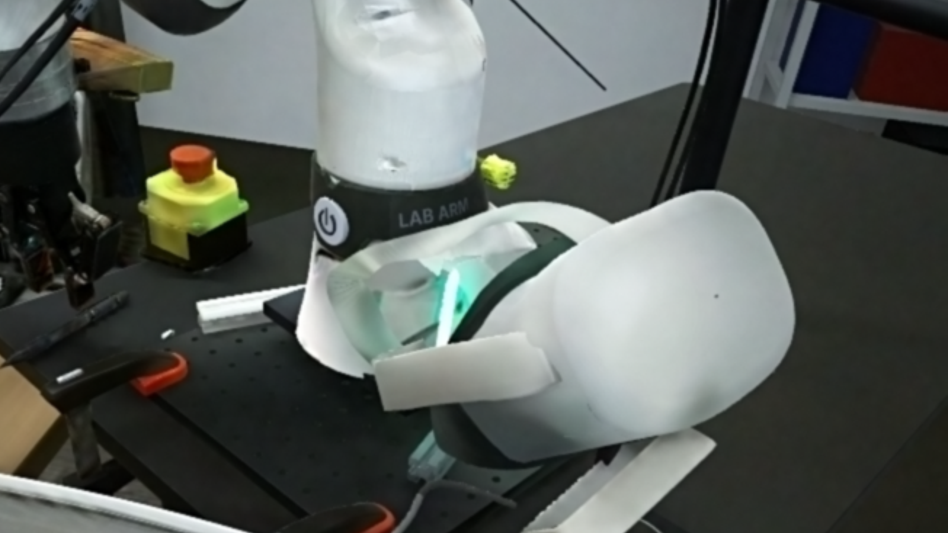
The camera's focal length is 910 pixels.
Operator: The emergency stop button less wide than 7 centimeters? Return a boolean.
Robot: False
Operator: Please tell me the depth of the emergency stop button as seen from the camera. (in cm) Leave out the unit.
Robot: 81.7
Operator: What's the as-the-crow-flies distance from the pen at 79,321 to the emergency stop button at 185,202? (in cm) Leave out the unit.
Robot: 14.7
